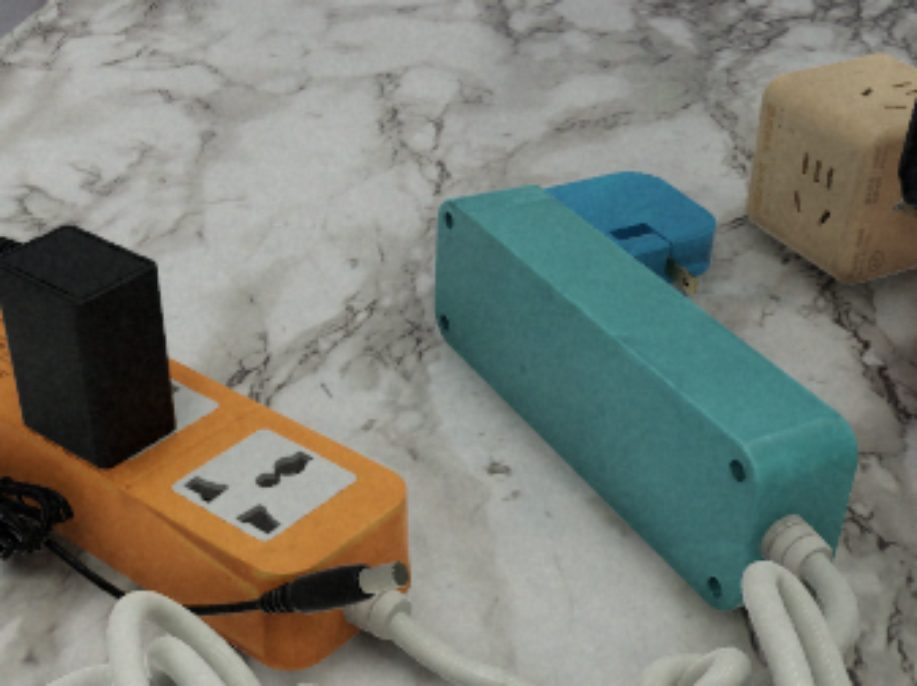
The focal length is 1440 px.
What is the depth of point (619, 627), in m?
0.36
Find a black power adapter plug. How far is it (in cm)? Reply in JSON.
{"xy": [93, 412], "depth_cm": 35.1}
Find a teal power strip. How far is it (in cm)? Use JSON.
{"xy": [597, 336], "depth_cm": 38.0}
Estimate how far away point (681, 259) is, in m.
0.49
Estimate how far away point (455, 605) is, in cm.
36.7
